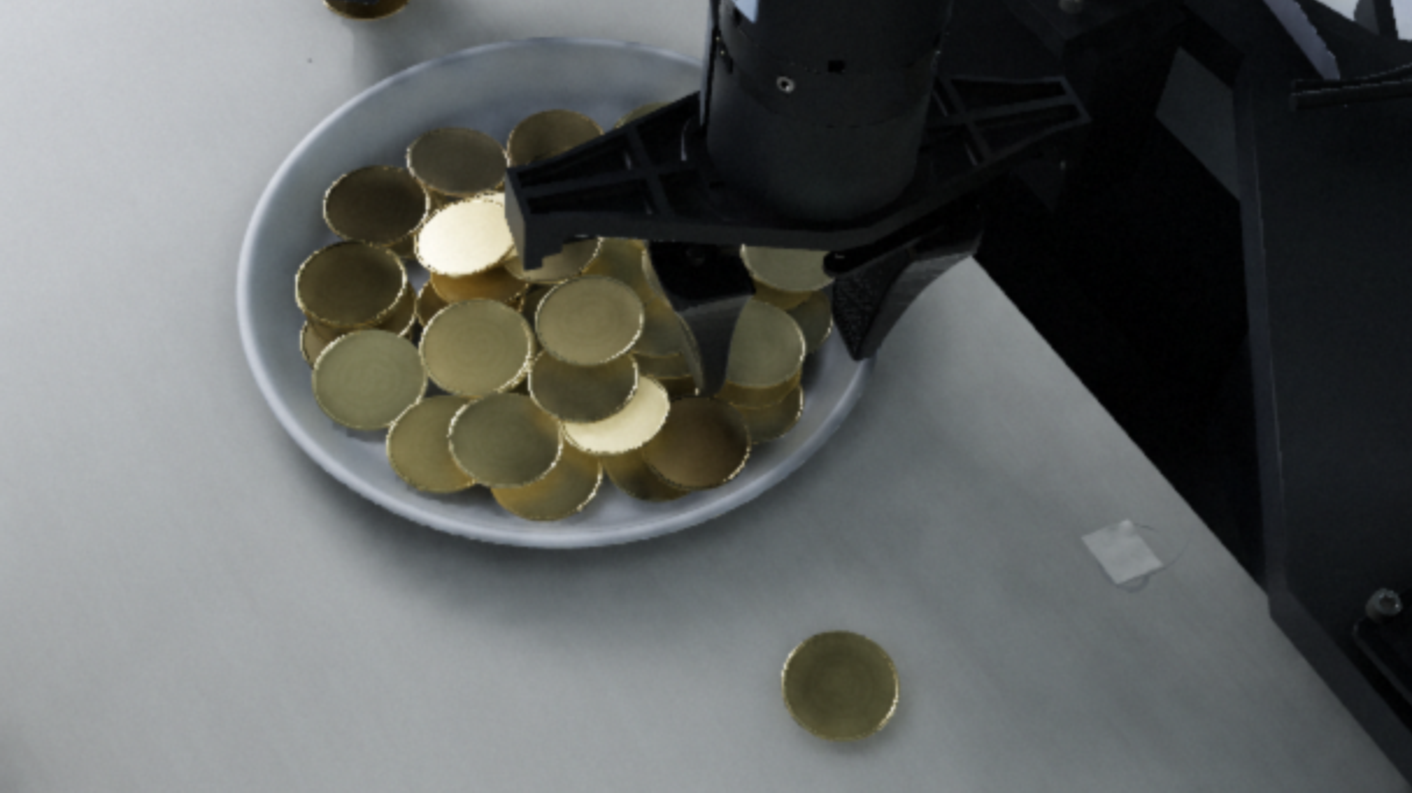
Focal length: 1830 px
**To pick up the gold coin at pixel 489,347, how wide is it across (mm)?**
33 mm.

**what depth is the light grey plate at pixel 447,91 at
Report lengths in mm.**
622 mm.

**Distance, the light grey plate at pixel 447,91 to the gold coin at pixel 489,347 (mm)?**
108 mm.

